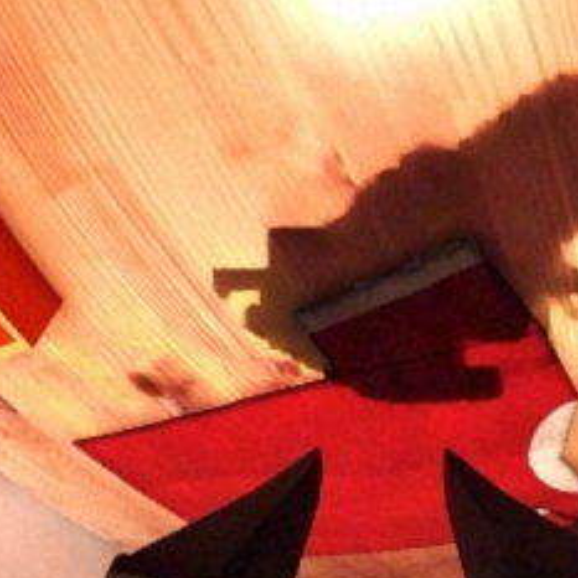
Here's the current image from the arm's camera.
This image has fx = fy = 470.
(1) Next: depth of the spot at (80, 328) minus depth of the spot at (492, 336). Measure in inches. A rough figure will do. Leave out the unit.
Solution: 3
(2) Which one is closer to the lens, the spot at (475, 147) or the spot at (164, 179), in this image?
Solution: spot at (475, 147)
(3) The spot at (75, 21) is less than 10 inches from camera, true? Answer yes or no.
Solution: yes
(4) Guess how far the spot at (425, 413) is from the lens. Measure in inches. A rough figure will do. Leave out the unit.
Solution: 11
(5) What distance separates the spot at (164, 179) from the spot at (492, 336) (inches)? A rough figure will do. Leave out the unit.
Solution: 7
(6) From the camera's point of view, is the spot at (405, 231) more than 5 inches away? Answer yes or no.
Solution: yes
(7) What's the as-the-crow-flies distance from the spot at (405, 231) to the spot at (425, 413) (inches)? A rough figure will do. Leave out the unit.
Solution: 5
